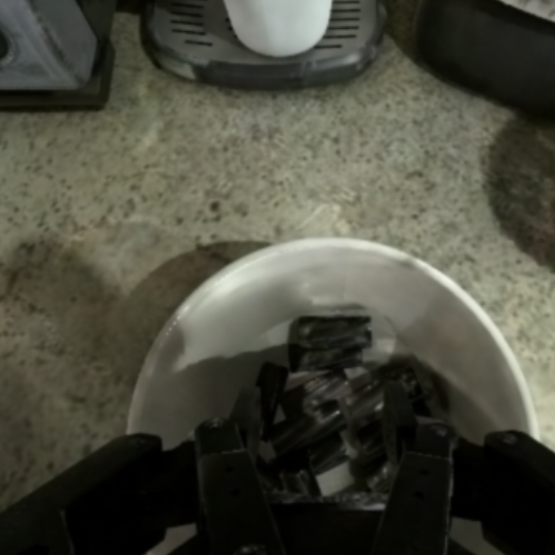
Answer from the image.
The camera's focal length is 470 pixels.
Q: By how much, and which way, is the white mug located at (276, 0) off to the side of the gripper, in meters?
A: For the fingers to line up with the white mug located at (276, 0), the hand should shift 0.026 m to the left.
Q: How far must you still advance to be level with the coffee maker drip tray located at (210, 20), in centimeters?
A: Along where the gripper points, the separation between its tips and the coffee maker drip tray located at (210, 20) is 15.9 cm.
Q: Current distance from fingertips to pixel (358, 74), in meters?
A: Straight-line range from the fingertips to pixel (358, 74): 0.236 m.
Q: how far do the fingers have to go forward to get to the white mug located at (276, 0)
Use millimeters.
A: The fingertips would draw level with the white mug located at (276, 0) after a forward move of 99 mm.
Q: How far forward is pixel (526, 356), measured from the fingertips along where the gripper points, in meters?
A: Moving straight along its axis, the tool tip reaches the level of pixel (526, 356) after 0.088 m.
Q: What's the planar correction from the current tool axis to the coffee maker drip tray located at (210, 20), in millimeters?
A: Aligning the claw with the coffee maker drip tray located at (210, 20) in the tool frame takes 77 mm to the left and 208 mm up.
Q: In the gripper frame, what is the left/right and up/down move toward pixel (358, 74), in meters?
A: The alignment correction needed for pixel (358, 74) in the gripper's own frame is 0.025 m to the right and 0.172 m up.
